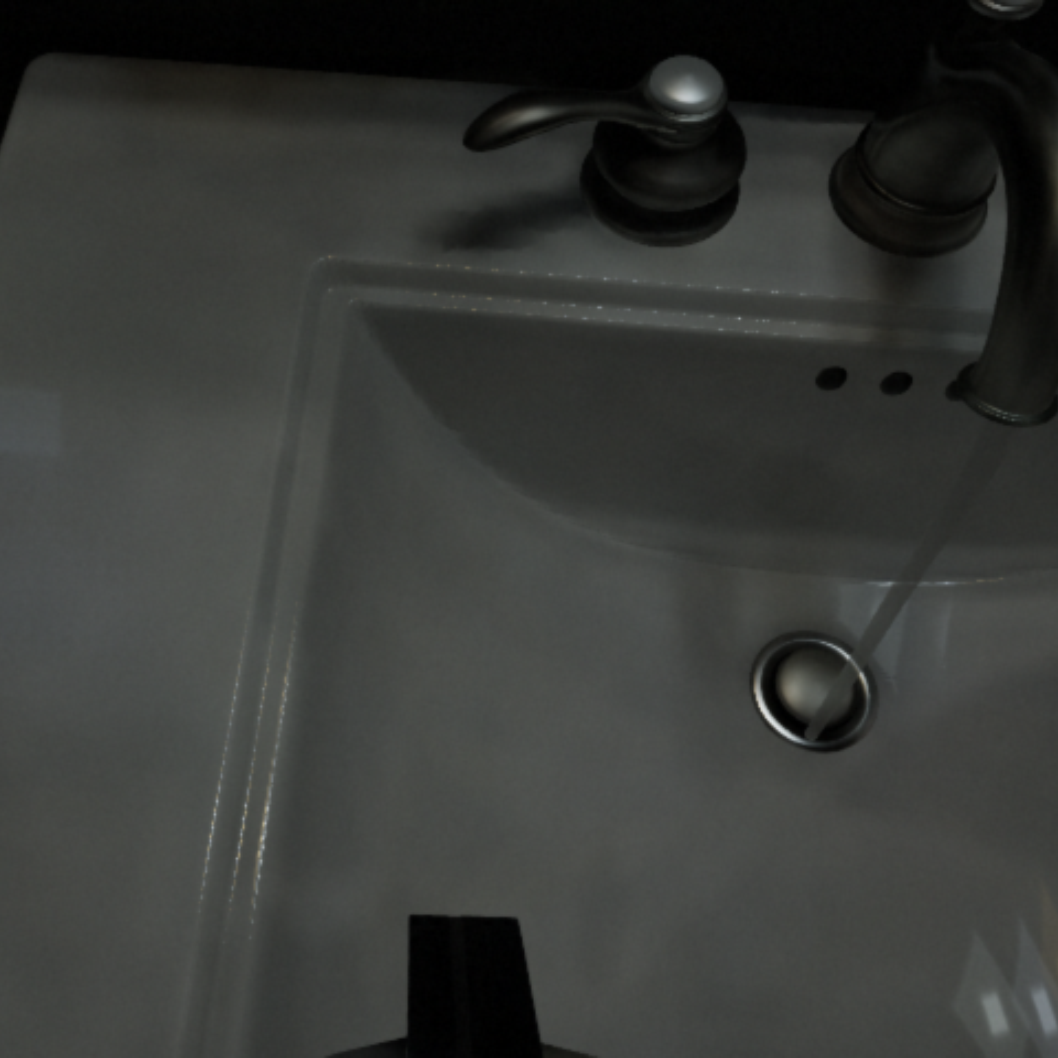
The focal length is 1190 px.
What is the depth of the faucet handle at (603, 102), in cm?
45.0
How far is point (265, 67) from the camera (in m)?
0.521
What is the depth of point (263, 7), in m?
0.492
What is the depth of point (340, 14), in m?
0.491
